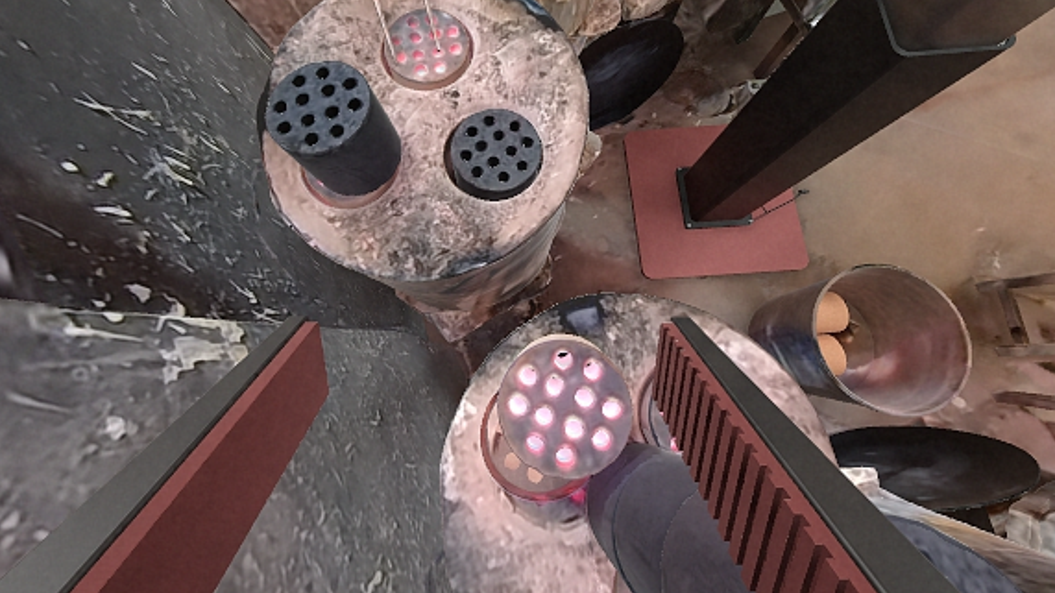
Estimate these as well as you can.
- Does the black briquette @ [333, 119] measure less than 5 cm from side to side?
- No.
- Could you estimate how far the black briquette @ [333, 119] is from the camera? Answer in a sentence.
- Looking through the camera, the black briquette @ [333, 119] is about 39.5 cm away.
